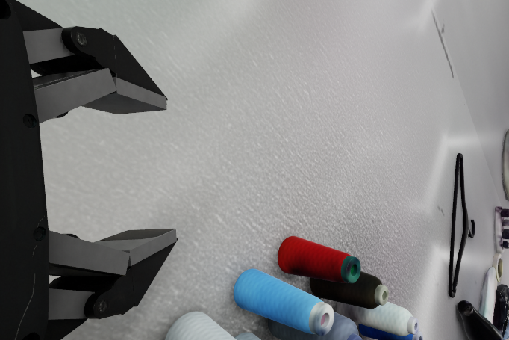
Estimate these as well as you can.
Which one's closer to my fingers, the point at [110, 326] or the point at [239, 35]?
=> the point at [110, 326]
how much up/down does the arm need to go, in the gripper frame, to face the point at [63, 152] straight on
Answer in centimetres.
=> 1.1 centimeters up
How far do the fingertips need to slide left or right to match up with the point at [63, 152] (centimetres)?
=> 11.5 centimeters to the left
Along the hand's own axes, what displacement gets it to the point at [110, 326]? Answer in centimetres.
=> 9.2 centimeters to the left, 13.6 centimeters down, 8.7 centimeters forward
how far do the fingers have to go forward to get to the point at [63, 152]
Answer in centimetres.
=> 6.9 centimeters
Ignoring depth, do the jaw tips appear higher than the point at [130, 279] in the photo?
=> yes
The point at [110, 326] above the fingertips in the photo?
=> no
